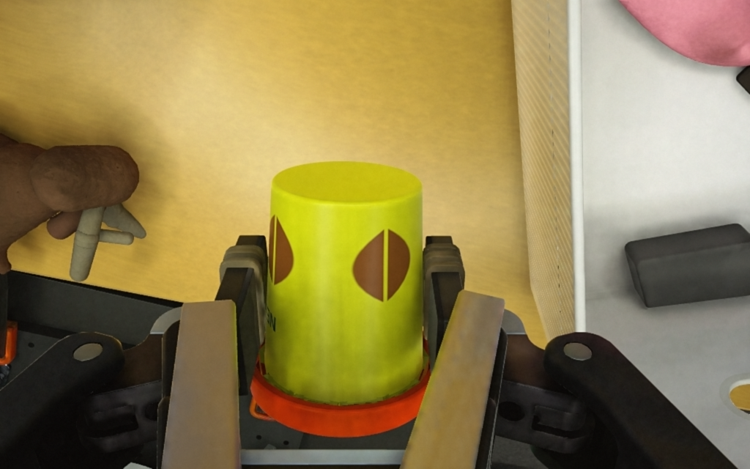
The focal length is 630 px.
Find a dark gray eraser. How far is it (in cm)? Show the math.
Pixel: (674, 272)
Opposite edges: (686, 231), (694, 302)
Size in the image = sqrt((694 - 686)^2 + (302 - 231)^2) = 71 px
True size ≈ 4.7 cm
Distance = focal length * true size / size in the image = 630 * 4.7 / 71 = 41.7 cm
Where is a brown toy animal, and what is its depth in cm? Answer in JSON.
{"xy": [99, 190], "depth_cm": 36.4}
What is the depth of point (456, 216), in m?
0.426
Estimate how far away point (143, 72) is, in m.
0.384
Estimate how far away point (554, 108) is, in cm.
27.1
